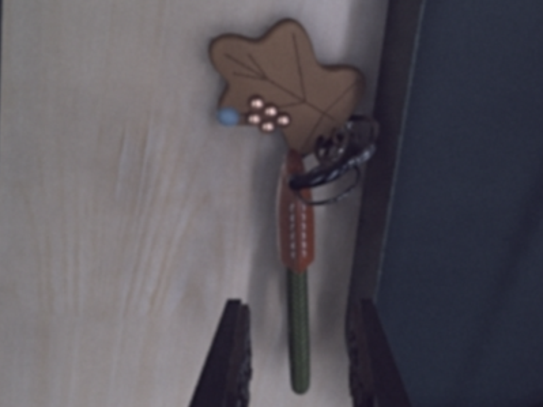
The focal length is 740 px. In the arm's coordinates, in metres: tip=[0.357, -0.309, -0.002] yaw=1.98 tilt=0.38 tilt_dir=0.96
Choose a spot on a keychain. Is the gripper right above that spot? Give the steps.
Keychain: pixel (286, 74)
Where the gripper would land: (262, 206)
Error right in the image ≈ 0.007 m
Error up in the image ≈ 0.055 m
Image right, in the arm's axes = (cos(yaw), sin(yaw)) = (cos(1.98), sin(1.98)) = (-0.398, 0.917)
Image up, in the arm's axes = (-sin(yaw), cos(yaw)) = (-0.917, -0.398)
Move = error right × image right + error up × image up = 0.007 × (-0.398, 0.917) + 0.055 × (-0.917, -0.398) = (-0.053, -0.015) m
New position = tip + move = (0.357, -0.309) + (-0.053, -0.015) = (0.304, -0.324) m
Length of the move = √((-0.053)² + (-0.015)²) = 0.055 m
Lined up (within 0.02 m)? 0.055 ≥ 0.02, so no
